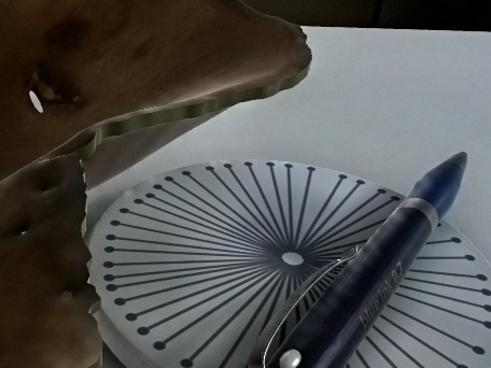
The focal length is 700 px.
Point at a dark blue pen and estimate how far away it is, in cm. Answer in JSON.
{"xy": [341, 321], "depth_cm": 13.7}
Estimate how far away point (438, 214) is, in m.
0.181
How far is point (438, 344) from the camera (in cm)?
15.0
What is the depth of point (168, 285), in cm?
16.1
